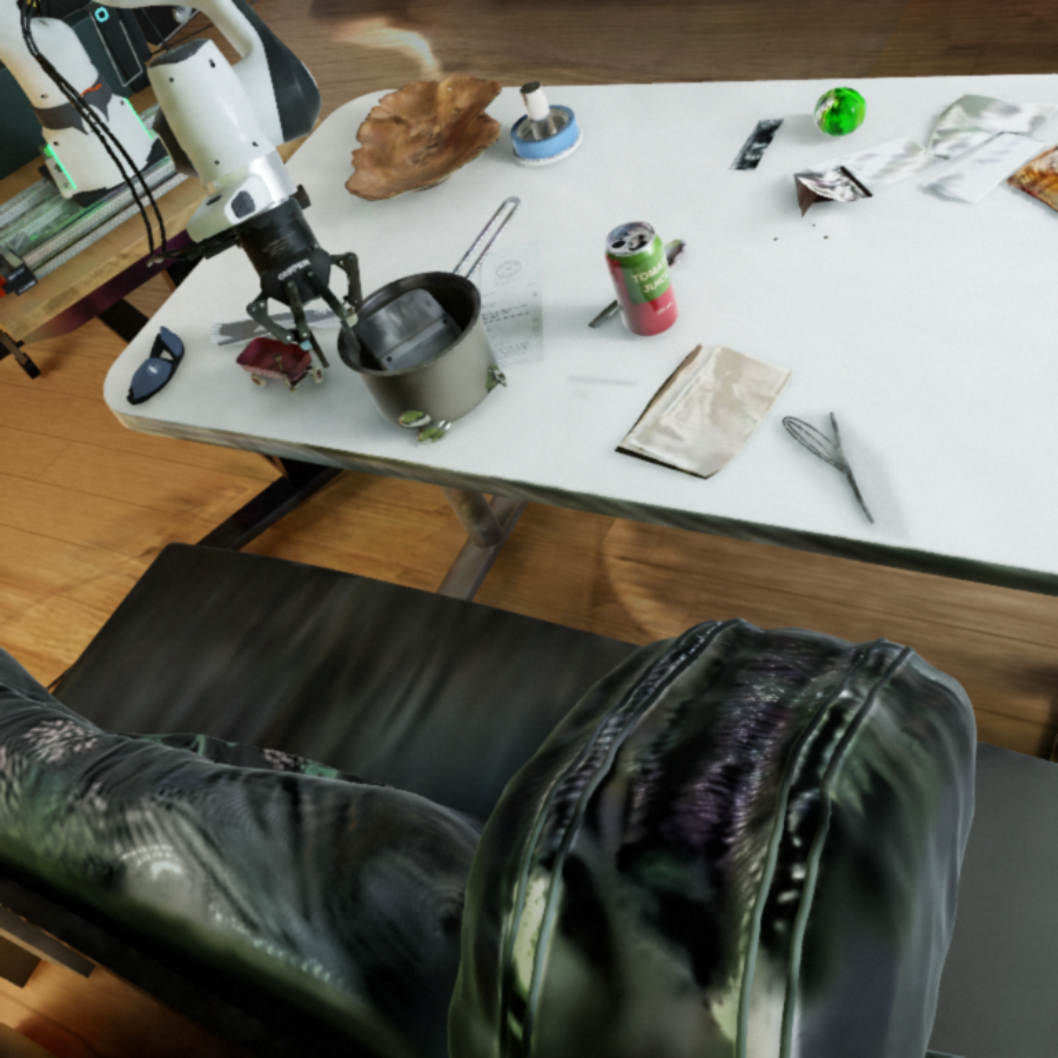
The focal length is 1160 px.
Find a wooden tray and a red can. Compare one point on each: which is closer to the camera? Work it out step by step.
Wooden tray: pixel (420, 130), depth ≈ 176.6 cm
Red can: pixel (628, 252), depth ≈ 125.1 cm
Comparison: 125.1 < 176.6
Answer: red can
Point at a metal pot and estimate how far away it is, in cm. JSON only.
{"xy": [455, 390], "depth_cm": 130.6}
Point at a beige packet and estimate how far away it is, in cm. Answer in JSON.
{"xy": [704, 394], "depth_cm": 123.9}
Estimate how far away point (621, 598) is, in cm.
204.4
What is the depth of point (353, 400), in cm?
142.4
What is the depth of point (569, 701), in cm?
130.8
